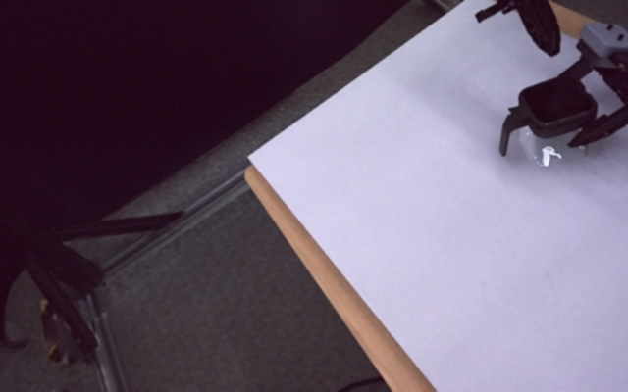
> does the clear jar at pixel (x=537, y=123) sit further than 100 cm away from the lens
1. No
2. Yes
1
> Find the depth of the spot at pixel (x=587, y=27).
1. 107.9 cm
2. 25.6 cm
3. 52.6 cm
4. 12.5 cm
3
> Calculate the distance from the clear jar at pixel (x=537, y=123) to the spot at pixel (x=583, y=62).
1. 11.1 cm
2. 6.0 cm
1
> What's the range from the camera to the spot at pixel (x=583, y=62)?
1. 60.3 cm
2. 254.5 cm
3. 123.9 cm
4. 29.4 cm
1
